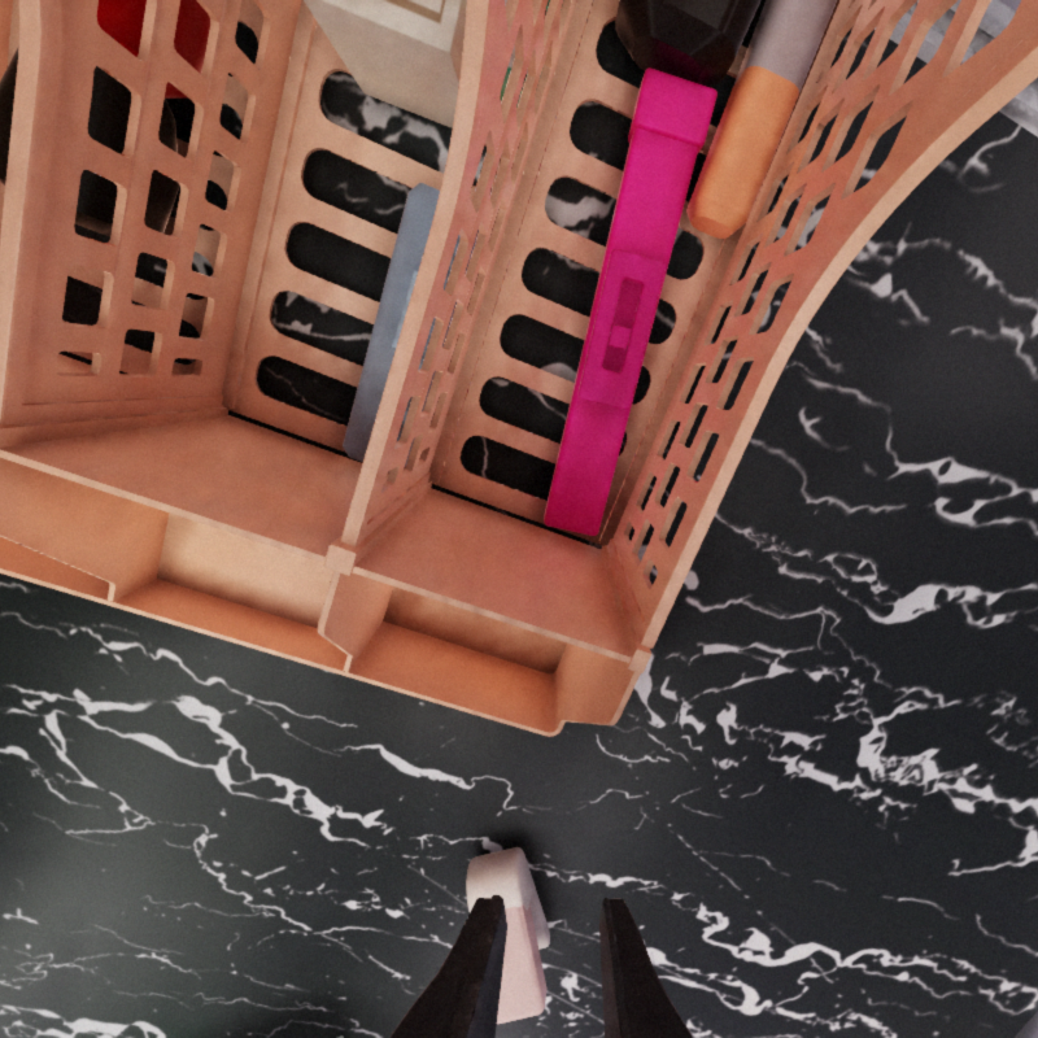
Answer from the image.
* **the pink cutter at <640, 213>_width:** 2.2 cm
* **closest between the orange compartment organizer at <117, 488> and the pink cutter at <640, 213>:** the orange compartment organizer
